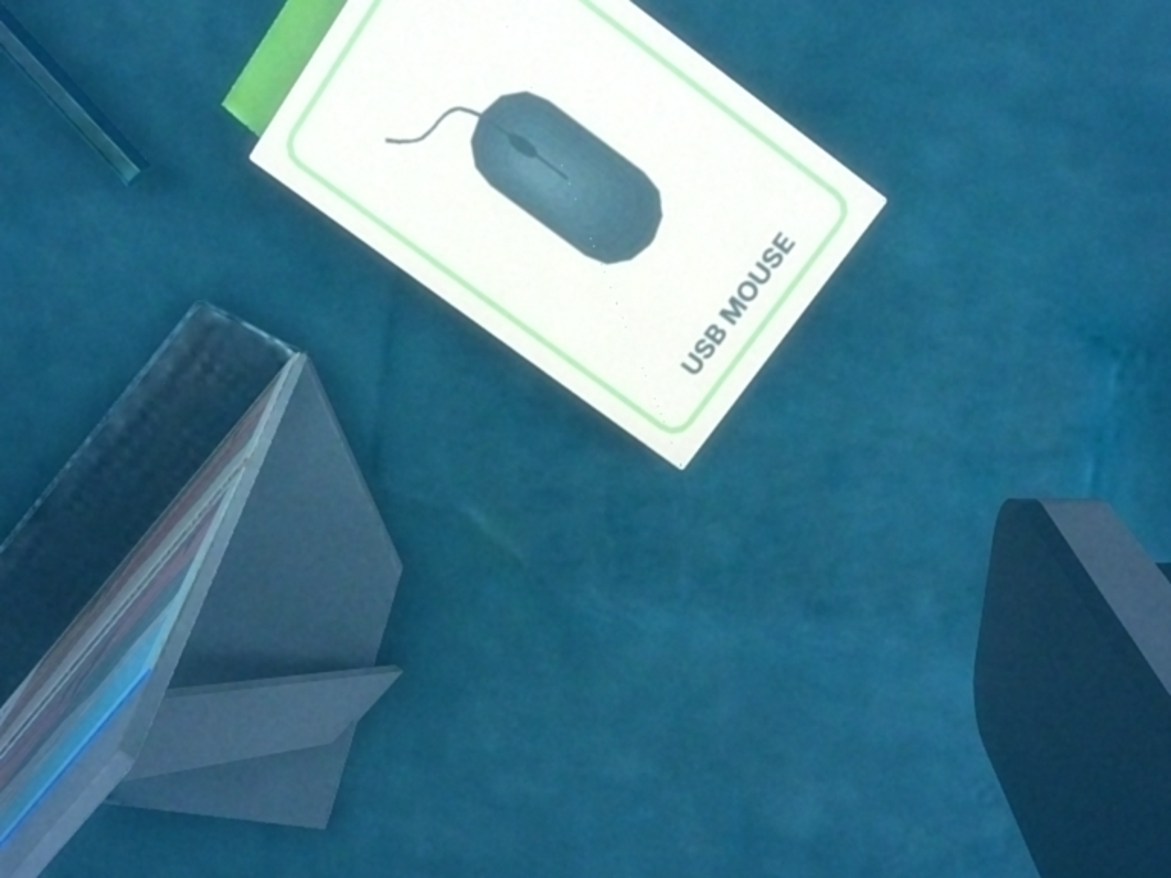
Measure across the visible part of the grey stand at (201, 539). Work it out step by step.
Actual size: about 15.4 cm
Edges: (201, 300), (201, 815)
Size in pixels = 815 - 300 = 515 px
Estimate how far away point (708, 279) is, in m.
0.319
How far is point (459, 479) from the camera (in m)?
0.374
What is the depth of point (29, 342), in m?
0.367
